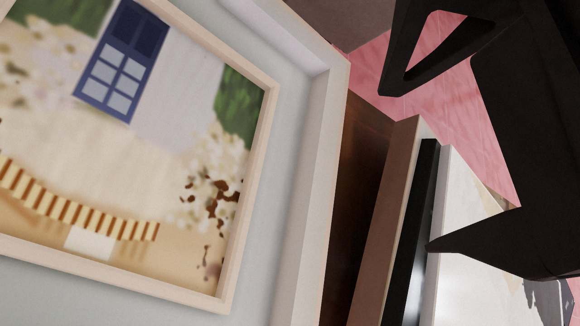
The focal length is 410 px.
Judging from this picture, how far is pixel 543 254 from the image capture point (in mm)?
106

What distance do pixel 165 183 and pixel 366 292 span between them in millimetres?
154

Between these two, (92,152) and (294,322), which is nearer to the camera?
(92,152)

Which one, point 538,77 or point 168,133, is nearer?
point 538,77

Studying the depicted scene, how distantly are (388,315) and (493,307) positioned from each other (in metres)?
0.118

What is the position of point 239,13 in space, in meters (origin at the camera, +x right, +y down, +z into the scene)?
(-0.033, -0.098, 0.266)

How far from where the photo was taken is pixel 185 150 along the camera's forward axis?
0.216 metres

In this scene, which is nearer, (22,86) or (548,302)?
(22,86)

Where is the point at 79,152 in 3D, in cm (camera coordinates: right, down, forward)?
(-9.3, -0.4, 17.9)

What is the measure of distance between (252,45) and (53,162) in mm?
148

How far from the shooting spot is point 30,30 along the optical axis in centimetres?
17.7

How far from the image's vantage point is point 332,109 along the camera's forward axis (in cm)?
28.8

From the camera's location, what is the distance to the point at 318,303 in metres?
0.234

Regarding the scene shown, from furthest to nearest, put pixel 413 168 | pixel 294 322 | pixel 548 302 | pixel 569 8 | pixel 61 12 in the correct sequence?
1. pixel 548 302
2. pixel 413 168
3. pixel 294 322
4. pixel 61 12
5. pixel 569 8

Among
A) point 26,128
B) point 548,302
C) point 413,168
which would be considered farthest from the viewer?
point 548,302

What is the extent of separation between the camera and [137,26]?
0.703ft

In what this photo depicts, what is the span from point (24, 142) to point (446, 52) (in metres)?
0.190

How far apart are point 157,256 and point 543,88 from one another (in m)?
0.168

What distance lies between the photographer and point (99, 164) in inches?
7.23

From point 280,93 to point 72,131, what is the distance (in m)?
0.140

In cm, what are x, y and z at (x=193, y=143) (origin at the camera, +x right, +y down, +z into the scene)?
(-5.3, -1.0, 22.1)

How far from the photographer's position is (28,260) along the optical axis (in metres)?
0.153

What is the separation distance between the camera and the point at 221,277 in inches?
8.30
